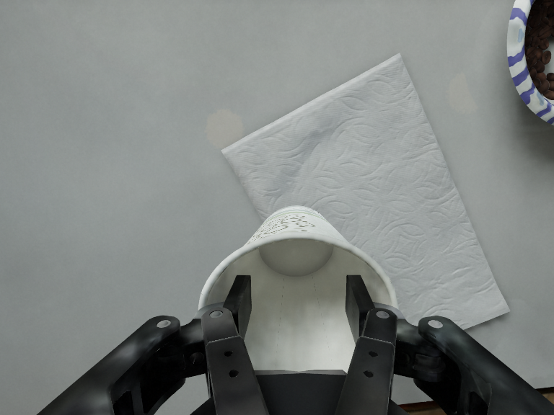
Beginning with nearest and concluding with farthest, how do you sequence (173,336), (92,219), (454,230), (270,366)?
(173,336) → (270,366) → (454,230) → (92,219)

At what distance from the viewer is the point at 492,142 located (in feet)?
0.92

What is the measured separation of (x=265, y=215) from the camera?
1.009ft

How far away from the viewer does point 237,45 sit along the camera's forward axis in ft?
0.91

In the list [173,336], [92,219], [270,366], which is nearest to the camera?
[173,336]

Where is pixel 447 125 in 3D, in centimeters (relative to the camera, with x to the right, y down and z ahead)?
(15.6, -7.4, 28.1)

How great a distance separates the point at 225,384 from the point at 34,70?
32.9 centimetres

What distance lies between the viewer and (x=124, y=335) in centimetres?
35.3

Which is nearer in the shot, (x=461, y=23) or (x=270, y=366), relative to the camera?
(x=270, y=366)

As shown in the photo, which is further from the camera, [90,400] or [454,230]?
[454,230]

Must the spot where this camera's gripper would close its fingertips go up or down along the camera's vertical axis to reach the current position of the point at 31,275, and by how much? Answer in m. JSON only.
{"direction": "down", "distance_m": 0.025}

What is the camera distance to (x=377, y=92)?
27.5 centimetres

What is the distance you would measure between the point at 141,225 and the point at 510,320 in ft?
1.29

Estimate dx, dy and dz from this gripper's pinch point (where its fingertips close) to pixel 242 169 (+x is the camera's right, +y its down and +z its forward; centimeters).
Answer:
(-4.4, -8.0, 12.2)

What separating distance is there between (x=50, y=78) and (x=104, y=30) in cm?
6.5

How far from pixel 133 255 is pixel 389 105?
0.935 ft

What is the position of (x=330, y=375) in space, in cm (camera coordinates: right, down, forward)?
(1.7, 5.2, 9.7)

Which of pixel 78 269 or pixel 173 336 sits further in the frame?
pixel 78 269

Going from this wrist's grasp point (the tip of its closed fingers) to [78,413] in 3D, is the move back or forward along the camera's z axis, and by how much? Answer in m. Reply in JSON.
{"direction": "back", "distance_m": 0.090}

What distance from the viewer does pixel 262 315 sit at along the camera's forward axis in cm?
20.1

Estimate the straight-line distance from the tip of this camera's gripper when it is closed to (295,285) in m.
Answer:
0.07

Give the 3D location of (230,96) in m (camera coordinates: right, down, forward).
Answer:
(-0.040, -0.099, 0.286)

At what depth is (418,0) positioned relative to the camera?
0.847 feet

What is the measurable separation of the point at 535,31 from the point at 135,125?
353 mm

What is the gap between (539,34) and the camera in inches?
9.92

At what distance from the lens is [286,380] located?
9.6 centimetres

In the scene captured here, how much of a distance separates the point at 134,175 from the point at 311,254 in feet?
0.60
